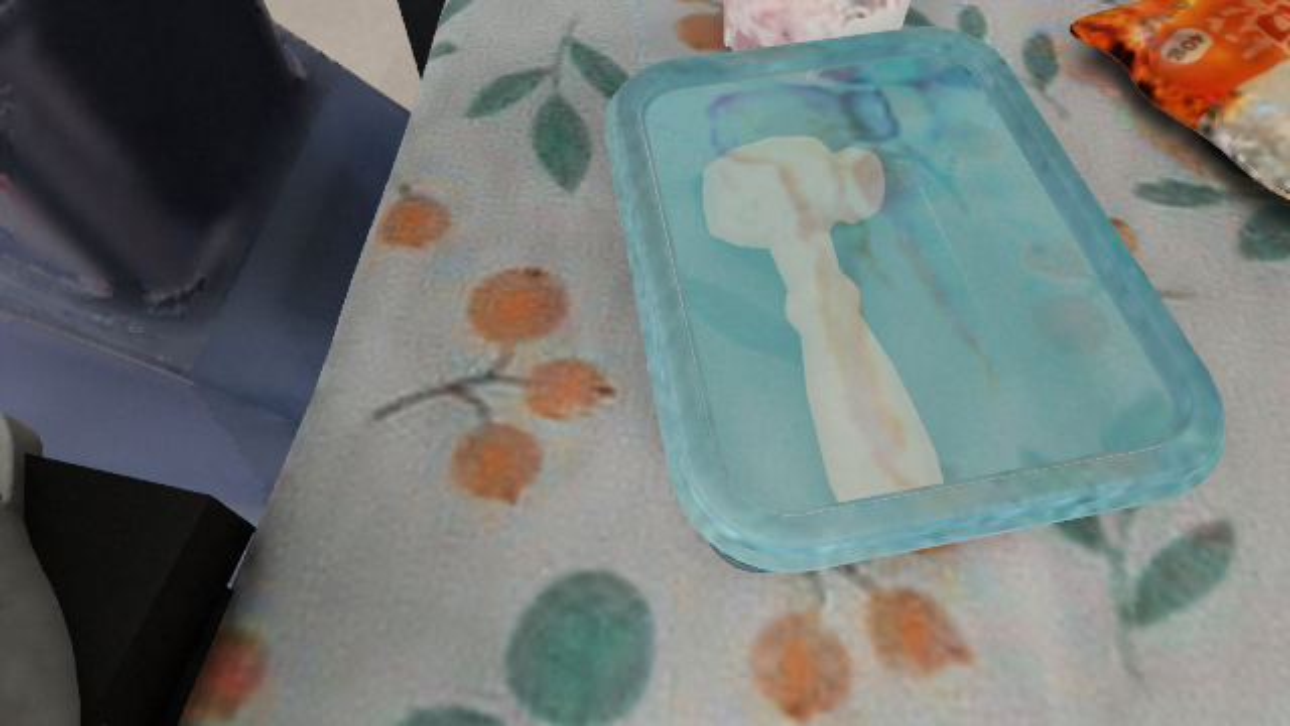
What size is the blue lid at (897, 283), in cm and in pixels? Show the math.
Real span: about 11.4 cm
Edges: (643, 334), (1122, 240)
Span in the image = sqrt((1122 - 643)^2 + (334 - 240)^2) = 488 px
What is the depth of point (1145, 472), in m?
0.144
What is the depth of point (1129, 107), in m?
0.267
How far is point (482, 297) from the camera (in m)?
0.222
